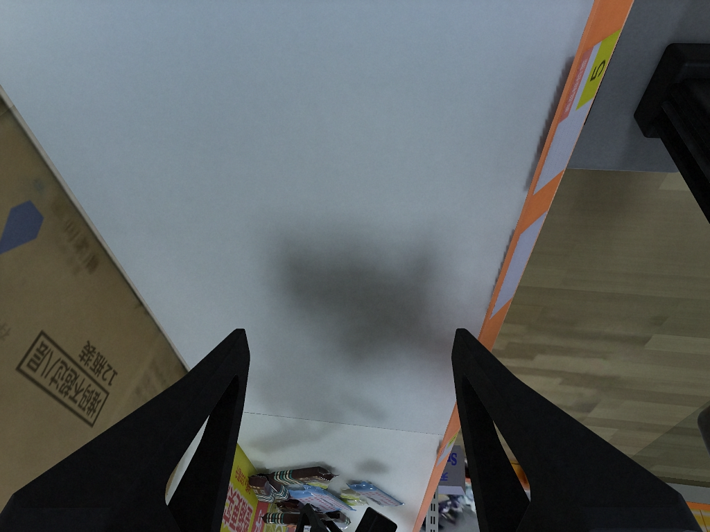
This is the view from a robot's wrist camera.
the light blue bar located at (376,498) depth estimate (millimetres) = 793
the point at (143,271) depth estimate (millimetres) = 360
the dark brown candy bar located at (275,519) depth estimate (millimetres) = 662
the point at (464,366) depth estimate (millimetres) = 132
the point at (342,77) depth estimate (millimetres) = 214
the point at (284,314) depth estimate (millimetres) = 382
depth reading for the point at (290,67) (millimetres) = 213
